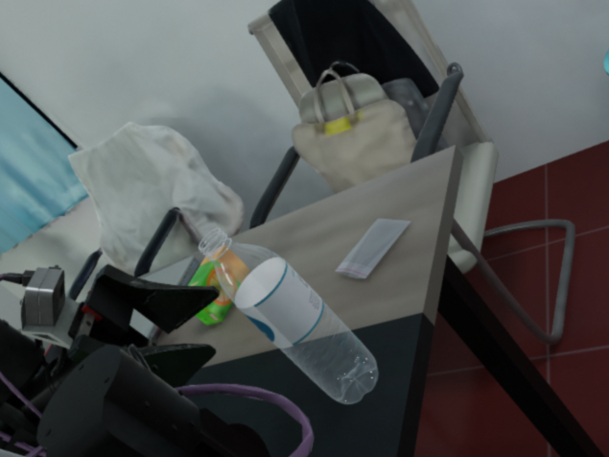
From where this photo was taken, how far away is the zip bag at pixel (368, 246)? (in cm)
It's 75cm away.
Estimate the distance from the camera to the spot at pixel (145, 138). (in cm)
Close to 189cm.
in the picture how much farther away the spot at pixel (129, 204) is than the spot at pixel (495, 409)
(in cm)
That's about 70cm.
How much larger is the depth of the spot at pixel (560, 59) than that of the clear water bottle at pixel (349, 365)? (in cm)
That's about 114cm.
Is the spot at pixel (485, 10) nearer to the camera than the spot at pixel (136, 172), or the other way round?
The spot at pixel (485, 10) is in front.
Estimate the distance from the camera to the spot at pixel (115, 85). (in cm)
Estimated at 225cm.
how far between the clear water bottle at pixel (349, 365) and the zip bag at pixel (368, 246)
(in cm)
It's about 24cm.
